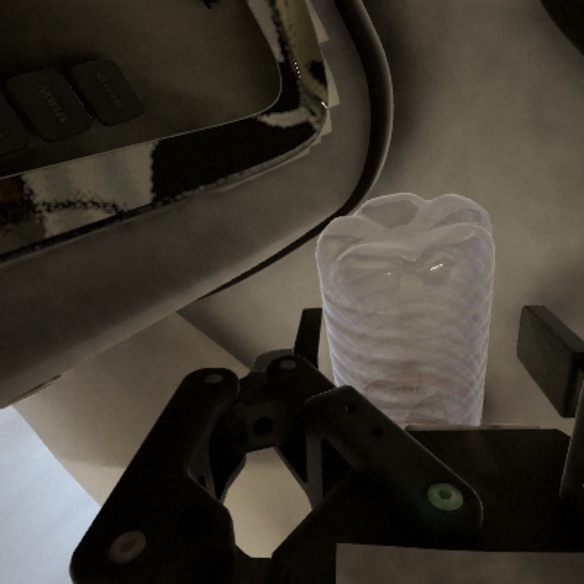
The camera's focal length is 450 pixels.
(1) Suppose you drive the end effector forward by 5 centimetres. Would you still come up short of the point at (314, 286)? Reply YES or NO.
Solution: YES
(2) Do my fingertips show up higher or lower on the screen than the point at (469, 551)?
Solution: higher
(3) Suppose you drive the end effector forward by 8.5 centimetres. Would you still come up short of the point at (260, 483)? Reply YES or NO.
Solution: NO
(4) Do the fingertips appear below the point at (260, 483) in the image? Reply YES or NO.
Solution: NO
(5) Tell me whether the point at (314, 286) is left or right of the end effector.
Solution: left
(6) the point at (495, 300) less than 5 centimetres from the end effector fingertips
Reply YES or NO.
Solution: YES
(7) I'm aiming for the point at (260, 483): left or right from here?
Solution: left
